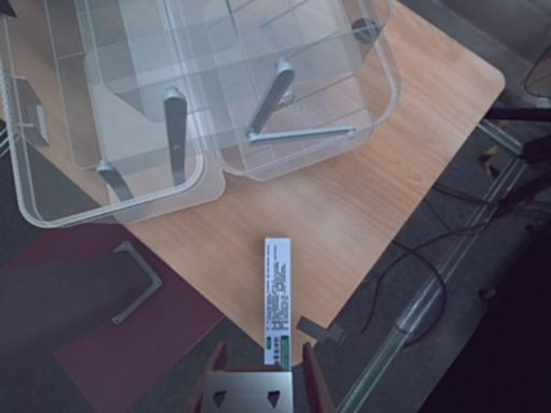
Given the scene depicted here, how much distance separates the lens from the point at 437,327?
0.839 metres

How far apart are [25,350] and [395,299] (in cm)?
113.0

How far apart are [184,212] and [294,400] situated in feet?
3.414

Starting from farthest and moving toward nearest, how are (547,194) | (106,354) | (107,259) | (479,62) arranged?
(547,194) → (106,354) → (107,259) → (479,62)

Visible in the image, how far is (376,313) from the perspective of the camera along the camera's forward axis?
2.772ft

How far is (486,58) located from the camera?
96.8cm

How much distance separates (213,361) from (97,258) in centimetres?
52.6

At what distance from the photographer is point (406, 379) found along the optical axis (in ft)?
2.684

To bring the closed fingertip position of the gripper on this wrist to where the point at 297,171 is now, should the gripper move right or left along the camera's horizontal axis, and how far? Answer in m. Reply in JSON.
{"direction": "right", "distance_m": 0.044}

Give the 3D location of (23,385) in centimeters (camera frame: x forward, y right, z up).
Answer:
(81.9, -114.9, -81.6)

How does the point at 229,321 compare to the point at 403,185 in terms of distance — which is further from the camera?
the point at 229,321

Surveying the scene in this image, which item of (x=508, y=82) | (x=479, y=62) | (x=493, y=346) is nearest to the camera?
(x=479, y=62)

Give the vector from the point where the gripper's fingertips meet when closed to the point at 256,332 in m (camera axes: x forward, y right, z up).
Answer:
(0.127, -0.019, -0.070)

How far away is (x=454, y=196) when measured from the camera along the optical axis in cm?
87.7

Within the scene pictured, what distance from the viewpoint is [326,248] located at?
27.7 cm

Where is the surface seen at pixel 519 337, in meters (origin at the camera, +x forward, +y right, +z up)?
(0.703, 0.953, -0.511)

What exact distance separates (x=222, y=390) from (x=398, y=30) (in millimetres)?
505

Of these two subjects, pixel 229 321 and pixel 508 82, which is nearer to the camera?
pixel 229 321

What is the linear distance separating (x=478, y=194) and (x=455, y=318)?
2.014 feet

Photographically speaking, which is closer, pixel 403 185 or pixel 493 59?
pixel 403 185

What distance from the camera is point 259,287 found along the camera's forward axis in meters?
0.271

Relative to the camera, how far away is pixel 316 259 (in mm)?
275

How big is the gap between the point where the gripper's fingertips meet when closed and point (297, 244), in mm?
157

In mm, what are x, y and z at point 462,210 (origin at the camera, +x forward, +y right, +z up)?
(889, 923, -19)

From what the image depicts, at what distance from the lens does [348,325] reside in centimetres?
84.0

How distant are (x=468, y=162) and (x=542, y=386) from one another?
2.901 feet

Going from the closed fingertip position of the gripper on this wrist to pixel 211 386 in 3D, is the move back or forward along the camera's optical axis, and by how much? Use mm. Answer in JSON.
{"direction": "back", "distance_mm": 82}
